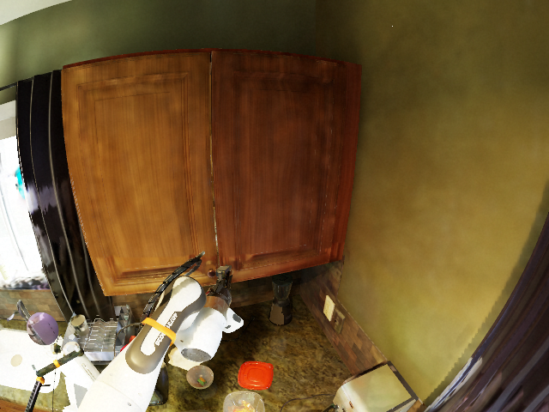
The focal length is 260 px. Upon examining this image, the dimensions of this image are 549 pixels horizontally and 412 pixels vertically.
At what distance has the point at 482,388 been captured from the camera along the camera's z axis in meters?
0.322

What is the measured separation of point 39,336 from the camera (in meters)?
0.776

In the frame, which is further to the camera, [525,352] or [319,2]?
[319,2]

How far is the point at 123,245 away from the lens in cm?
70.0

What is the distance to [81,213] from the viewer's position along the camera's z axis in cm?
61.8

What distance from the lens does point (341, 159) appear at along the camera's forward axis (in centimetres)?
86.8

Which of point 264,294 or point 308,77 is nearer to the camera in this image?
point 308,77

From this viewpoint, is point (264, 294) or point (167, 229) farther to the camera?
point (264, 294)

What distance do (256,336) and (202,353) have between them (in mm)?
822

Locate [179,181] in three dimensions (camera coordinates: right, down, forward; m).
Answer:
(-0.271, -0.070, 0.702)

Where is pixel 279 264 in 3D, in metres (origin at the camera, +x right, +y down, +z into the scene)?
(0.017, 0.211, 0.910)

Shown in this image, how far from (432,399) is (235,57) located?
1177 millimetres

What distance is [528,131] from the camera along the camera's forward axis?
0.310 metres

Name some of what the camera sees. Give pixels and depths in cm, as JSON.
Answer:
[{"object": "cylindrical container", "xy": [79, 321], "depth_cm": 103.8}, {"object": "red lid", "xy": [255, 370], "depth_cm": 101.9}, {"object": "blender", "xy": [284, 314], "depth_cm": 129.2}, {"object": "bowl", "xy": [207, 373], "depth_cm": 96.9}]

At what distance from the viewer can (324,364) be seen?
1060mm

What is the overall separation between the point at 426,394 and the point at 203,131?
1059mm

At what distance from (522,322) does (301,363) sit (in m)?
1.024

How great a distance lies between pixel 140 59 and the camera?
53.7 centimetres
